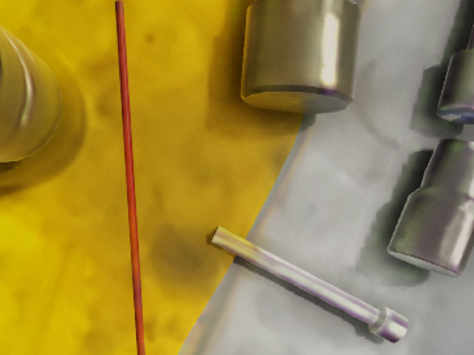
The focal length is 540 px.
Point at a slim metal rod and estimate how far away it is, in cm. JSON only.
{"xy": [379, 317], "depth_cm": 15.3}
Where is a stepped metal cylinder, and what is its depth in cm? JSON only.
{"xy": [439, 241], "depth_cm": 14.0}
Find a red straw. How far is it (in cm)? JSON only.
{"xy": [136, 283], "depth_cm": 15.2}
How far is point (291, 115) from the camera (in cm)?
15.3
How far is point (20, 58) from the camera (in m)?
0.114
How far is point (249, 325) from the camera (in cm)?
15.8
